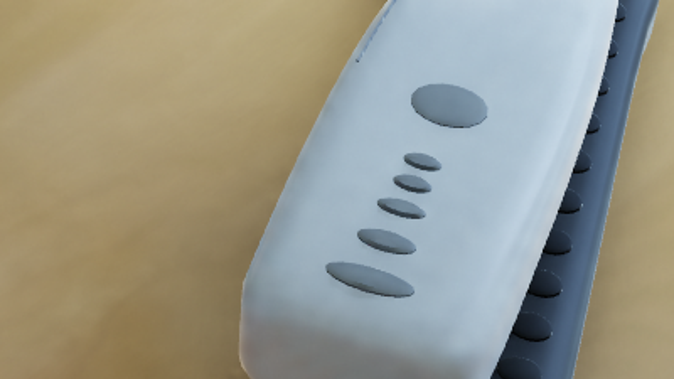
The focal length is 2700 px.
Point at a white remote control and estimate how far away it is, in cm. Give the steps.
Pixel: (411, 270)
Edges: (304, 143), (547, 238)
Apparent size = √((547 − 304)² + (238 − 143)²) = 261 px
True size ≈ 5.2 cm
Distance = focal length × true size / apparent size = 2700 × 5.2 / 261 = 53.8 cm
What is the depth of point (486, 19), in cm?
56.2
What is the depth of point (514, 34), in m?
0.558
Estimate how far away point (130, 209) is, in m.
0.604
